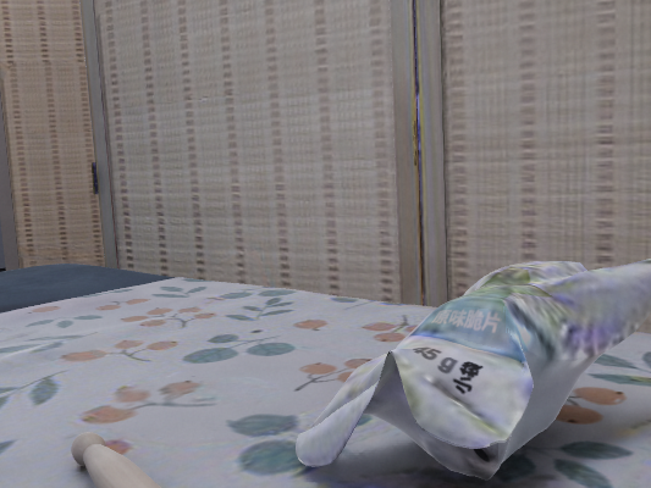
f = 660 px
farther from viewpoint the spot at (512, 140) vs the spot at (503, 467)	The spot at (512, 140).
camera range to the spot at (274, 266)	78.4 cm.
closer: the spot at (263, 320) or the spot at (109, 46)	The spot at (263, 320).
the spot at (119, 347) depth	47.8 cm.
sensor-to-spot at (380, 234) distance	70.1 cm.
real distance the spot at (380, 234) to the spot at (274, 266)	15.0 cm.
